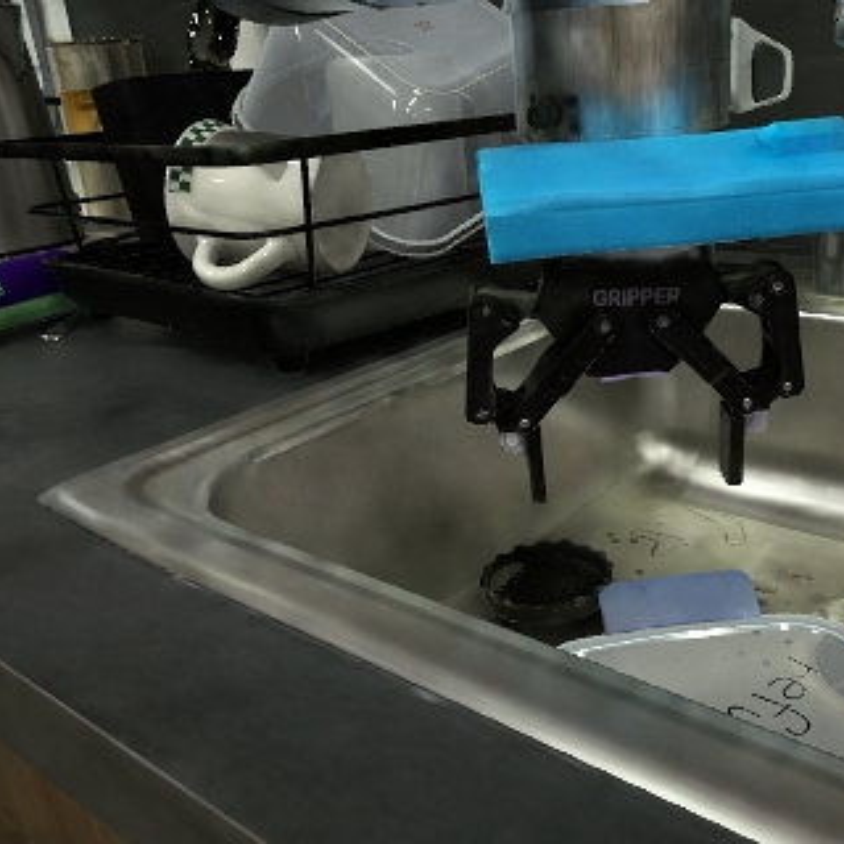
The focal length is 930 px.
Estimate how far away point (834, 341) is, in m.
0.565
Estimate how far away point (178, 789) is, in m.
0.219
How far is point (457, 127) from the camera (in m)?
0.530
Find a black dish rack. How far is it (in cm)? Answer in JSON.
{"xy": [88, 149], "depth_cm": 52.0}
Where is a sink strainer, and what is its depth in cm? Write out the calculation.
Location: (576, 573)
Endpoints: (482, 589), (611, 576)
Apparent span = sqrt((611 - 482)**2 + (589 - 576)**2) = 130 px
True span ~ 7.5 cm
Depth = focal length * true span / apparent span = 930 * 7.5 / 130 = 53.7 cm
